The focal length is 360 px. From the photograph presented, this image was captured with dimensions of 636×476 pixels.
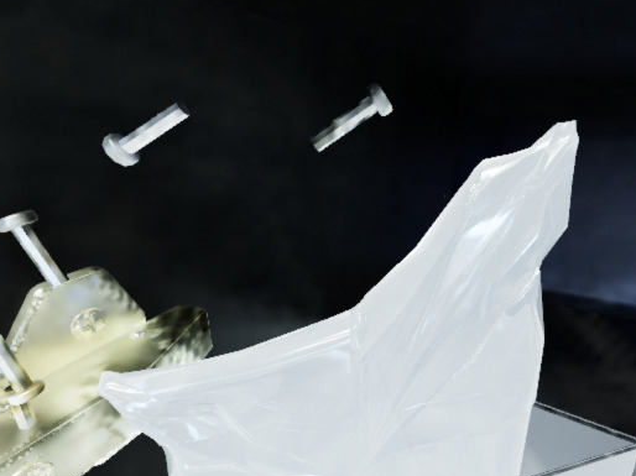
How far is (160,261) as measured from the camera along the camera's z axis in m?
0.121

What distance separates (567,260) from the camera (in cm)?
49.4

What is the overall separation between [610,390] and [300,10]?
47.7 centimetres

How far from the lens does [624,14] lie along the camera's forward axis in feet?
0.358

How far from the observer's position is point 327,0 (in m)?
0.115

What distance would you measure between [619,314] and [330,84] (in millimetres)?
566

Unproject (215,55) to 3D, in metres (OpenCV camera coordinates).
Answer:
(-0.032, -0.061, 0.126)

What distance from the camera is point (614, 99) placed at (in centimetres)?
40.4

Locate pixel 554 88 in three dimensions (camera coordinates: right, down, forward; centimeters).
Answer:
(32.3, -20.4, 43.5)

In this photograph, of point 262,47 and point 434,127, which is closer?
point 262,47

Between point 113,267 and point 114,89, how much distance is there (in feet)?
0.153

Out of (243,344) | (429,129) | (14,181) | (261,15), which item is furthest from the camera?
(429,129)

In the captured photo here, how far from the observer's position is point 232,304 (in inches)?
5.97

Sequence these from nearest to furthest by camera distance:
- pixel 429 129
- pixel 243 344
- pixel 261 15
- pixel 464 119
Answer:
1. pixel 261 15
2. pixel 243 344
3. pixel 429 129
4. pixel 464 119

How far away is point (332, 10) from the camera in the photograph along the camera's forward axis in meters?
0.126

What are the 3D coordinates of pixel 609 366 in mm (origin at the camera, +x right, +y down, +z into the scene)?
(356, 157, 391)

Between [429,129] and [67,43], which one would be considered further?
[429,129]

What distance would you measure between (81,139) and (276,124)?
76mm

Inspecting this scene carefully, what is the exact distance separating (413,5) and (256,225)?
101mm

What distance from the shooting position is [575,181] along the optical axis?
1.494 ft

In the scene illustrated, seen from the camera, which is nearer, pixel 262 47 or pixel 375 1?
pixel 375 1

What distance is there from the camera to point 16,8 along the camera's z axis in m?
0.083
